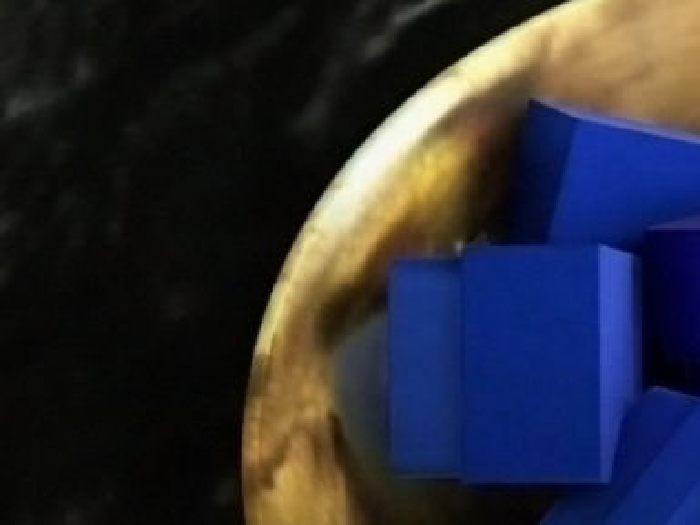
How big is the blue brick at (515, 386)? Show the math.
True size ~ 6.4 cm
Edges: (515, 246), (515, 484)
Size in pixels = 484 - 246 = 238 px
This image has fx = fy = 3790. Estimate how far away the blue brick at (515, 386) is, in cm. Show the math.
Distance = focal length * true size / size in pixels = 3790 * 6.4 / 238 = 101.9 cm
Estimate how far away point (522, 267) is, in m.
1.02
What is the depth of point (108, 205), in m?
1.17
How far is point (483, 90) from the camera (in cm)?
109.2
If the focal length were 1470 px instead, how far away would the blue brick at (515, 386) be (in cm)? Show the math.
Distance = focal length * true size / size in pixels = 1470 * 6.4 / 238 = 39.5 cm
